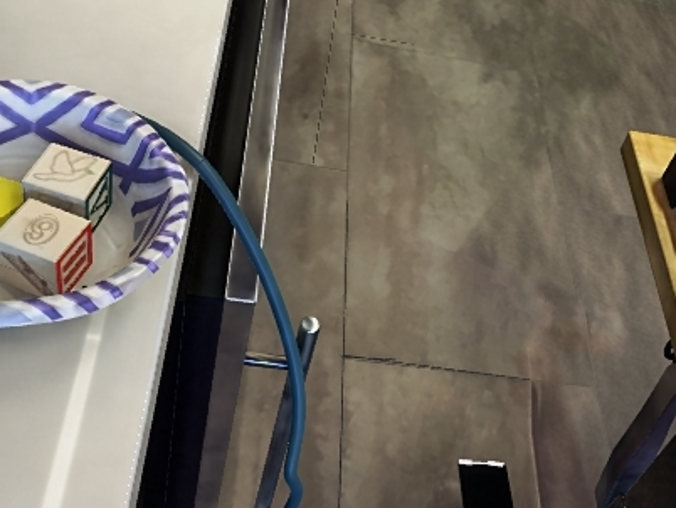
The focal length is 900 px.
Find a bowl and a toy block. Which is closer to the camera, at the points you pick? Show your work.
Bowl: pixel (150, 194), depth ≈ 44.1 cm
Toy block: pixel (52, 246), depth ≈ 39.3 cm
Depths: 39.3 < 44.1
Closer: toy block
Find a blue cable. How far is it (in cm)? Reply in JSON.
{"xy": [200, 167], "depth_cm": 48.4}
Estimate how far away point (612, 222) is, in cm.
191.4
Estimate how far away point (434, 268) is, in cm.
169.6
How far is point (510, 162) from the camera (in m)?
1.964
